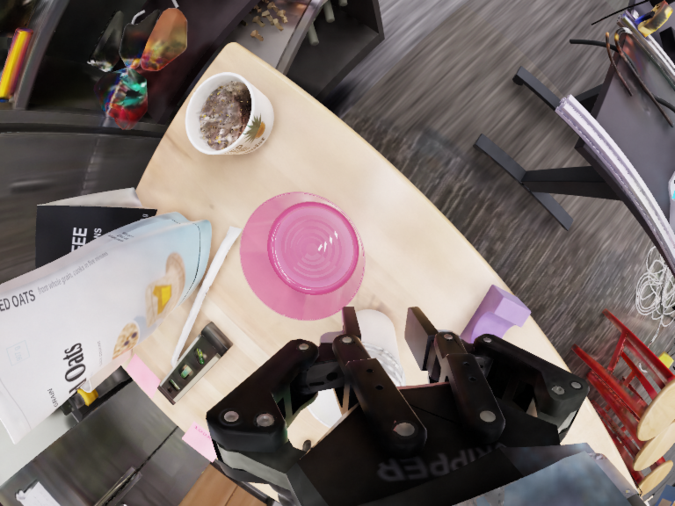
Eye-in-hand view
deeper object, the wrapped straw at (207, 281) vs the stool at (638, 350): The stool
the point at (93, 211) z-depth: 0.265 m
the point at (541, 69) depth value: 0.947 m
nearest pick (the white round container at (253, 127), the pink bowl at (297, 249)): The white round container
